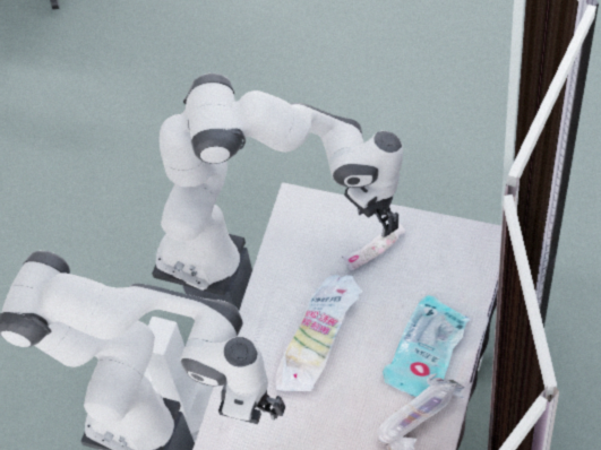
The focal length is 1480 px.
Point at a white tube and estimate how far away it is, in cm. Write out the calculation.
Position in the image: (359, 257)
Opposite edges: (346, 264), (398, 233)
Size in the image = sqrt((398 - 346)**2 + (264 - 233)**2) = 61 px
Real size ~ 16.2 cm
Distance from the camera = focal length * real size / size in the image = 1480 * 16.2 / 61 = 393.0 cm
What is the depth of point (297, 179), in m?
4.894
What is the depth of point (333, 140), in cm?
361.6
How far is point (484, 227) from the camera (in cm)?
399.4
